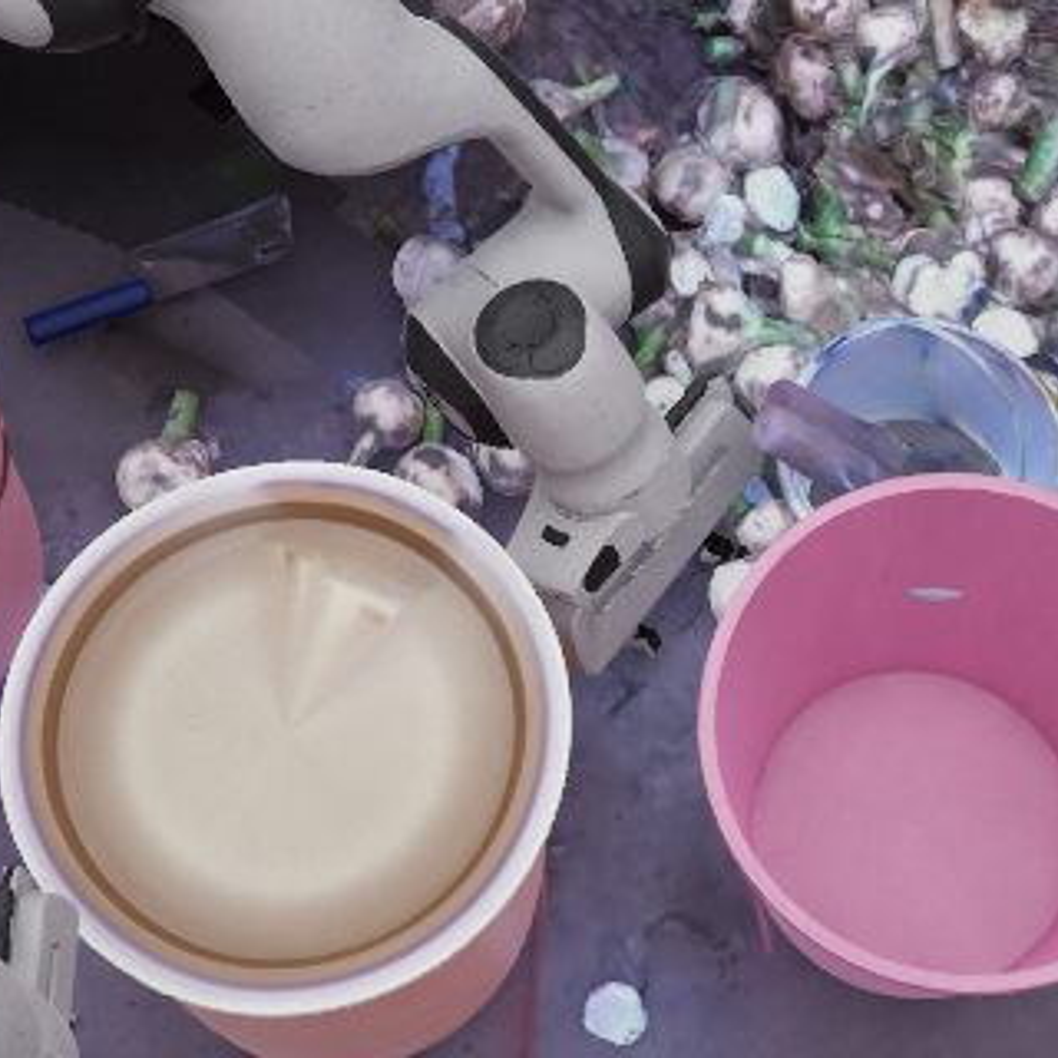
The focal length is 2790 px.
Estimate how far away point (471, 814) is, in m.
1.499
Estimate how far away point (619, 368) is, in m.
1.660
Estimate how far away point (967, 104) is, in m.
1.881
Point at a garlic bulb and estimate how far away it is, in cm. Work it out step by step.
Location: (990, 209)
Edges: (988, 176), (988, 241)
Size in the image = 241 - 176 = 65 px
Physical size ≈ 4.4 cm
Distance from the camera = focal length * physical size / size in the image = 2790 * 4.4 / 65 = 188.9 cm
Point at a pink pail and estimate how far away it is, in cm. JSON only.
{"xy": [1039, 788], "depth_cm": 182.7}
